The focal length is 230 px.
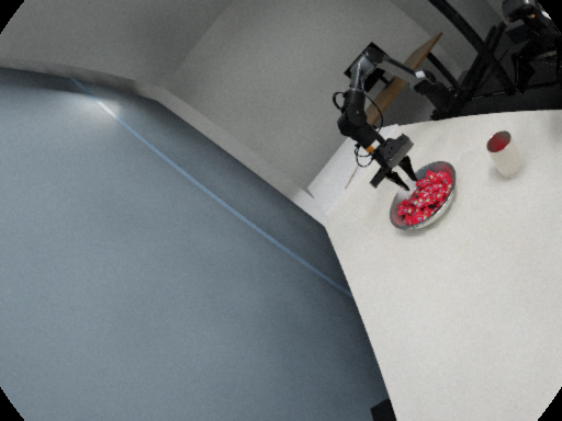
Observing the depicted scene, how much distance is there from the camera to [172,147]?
1.512 metres

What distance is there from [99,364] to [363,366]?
97.6cm

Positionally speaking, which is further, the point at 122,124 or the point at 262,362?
the point at 122,124

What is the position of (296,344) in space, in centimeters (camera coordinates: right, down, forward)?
(5.6, 47.0, 70.4)

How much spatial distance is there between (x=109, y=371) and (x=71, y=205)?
491 mm

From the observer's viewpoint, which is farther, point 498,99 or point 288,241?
point 288,241

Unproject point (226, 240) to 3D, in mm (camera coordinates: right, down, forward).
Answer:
(-245, 136, 1004)

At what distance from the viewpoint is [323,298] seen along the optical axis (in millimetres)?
1146

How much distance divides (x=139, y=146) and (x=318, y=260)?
1.425m

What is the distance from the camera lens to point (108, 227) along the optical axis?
551mm

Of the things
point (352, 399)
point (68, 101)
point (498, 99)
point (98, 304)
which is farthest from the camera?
point (68, 101)

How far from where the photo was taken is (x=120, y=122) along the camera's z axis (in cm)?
118.3

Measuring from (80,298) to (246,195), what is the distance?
4.828 ft

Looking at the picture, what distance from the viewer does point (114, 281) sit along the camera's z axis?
441 mm

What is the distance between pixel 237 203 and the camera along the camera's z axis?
1.492m

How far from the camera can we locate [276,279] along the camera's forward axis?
1011mm

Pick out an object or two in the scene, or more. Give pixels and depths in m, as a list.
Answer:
- steel bowl [422, 174]: 0.598 m

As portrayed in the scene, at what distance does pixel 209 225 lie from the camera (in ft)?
3.303
